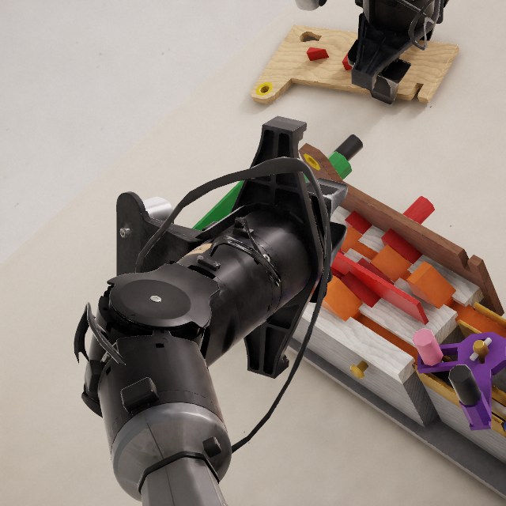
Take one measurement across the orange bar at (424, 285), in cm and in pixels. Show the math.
Actual size ≈ 2.5 cm
Opposite edges: (418, 296), (435, 268)
Apparent size = sqrt((435 - 418)^2 + (296 - 268)^2) = 33 px
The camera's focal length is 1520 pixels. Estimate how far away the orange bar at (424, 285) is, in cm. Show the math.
Depth = focal length * actual size / apparent size = 1520 * 2.5 / 33 = 115.2 cm
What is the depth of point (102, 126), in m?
1.464
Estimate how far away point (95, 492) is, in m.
1.251
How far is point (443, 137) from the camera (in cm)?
135.5
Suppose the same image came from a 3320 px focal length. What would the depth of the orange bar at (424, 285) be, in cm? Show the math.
Depth = focal length * actual size / apparent size = 3320 * 2.5 / 33 = 251.5 cm
